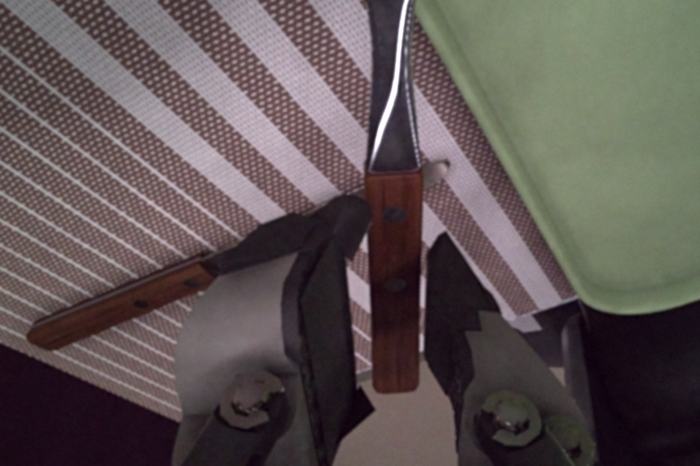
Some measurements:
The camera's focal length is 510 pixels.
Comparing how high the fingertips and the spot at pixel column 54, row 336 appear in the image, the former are higher.
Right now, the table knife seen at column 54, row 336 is 179 mm from the gripper tips.
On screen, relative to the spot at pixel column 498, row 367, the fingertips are higher.
